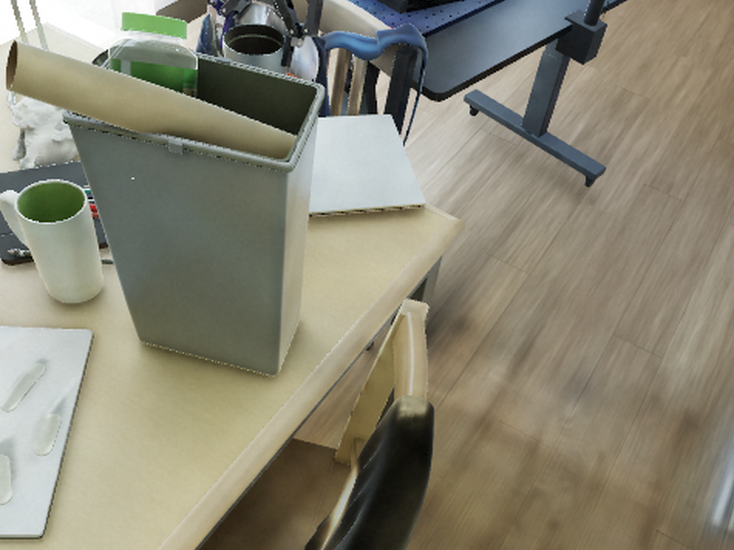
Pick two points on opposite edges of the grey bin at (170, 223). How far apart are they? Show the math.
True size ≈ 22.8 cm
Opposite edges: (92, 198), (307, 221)
Size in pixels = √((307 - 92)² + (221 - 198)²) = 216 px
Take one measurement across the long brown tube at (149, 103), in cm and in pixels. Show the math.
True size ≈ 4.7 cm
Opposite edges: (140, 132), (155, 85)
Size in pixels = √((155 - 140)² + (132 - 85)²) = 49 px
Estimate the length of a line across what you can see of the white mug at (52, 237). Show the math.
True size ≈ 16.0 cm
Opposite edges: (37, 182), (71, 302)
Size in pixels = √((71 - 37)² + (302 - 182)²) = 125 px
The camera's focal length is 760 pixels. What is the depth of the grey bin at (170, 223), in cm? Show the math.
Distance from the camera = focal length · true size / size in pixels = 760 · 22.8 / 216 = 80.2 cm
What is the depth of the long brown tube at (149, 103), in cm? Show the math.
Distance from the camera = focal length · true size / size in pixels = 760 · 4.7 / 49 = 72.9 cm
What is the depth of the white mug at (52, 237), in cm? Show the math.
Distance from the camera = focal length · true size / size in pixels = 760 · 16.0 / 125 = 97.3 cm
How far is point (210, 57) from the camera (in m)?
0.80
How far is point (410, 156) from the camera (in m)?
2.60
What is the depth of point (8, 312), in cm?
101.0
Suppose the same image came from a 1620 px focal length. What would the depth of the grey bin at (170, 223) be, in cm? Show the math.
Distance from the camera = focal length · true size / size in pixels = 1620 · 22.8 / 216 = 171.0 cm
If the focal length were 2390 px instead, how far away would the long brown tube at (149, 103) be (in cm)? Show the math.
Distance from the camera = focal length · true size / size in pixels = 2390 · 4.7 / 49 = 229.2 cm
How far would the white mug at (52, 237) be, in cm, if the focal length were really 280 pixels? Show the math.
Distance from the camera = focal length · true size / size in pixels = 280 · 16.0 / 125 = 35.8 cm
